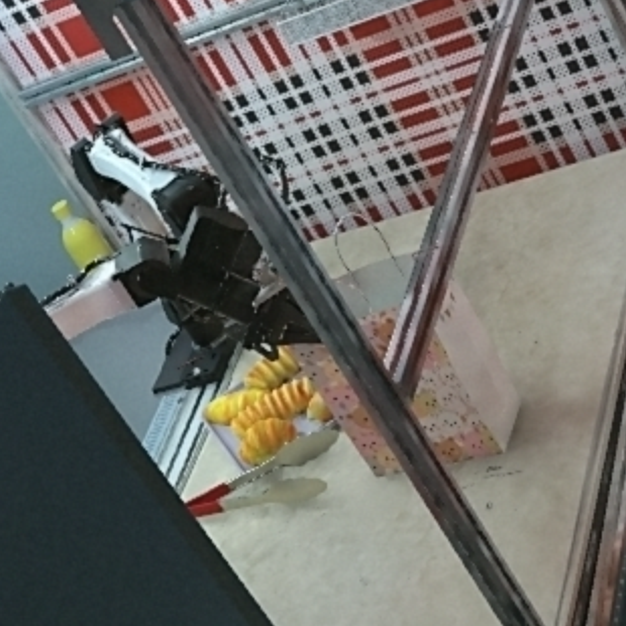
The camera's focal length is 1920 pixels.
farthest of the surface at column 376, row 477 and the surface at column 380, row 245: the surface at column 380, row 245
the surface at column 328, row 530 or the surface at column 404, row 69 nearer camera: the surface at column 328, row 530
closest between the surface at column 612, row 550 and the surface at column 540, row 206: the surface at column 612, row 550
